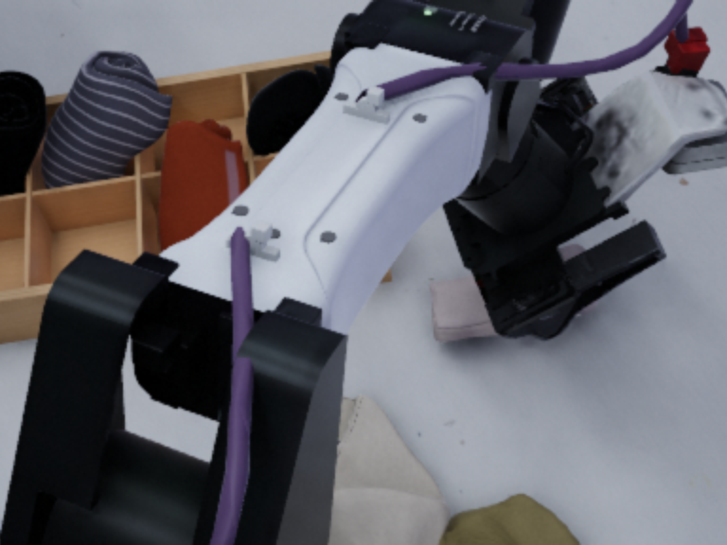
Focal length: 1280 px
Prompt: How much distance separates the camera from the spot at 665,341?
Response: roughly 31.1 inches

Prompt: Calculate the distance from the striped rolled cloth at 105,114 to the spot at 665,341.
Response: roughly 15.0 inches

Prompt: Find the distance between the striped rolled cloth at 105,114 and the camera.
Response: roughly 32.3 inches

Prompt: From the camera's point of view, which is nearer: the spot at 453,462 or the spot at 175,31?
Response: the spot at 453,462

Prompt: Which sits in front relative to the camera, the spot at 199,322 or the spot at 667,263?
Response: the spot at 199,322

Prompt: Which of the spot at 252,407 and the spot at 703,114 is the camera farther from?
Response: the spot at 703,114

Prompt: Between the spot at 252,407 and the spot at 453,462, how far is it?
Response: roughly 16.2 inches

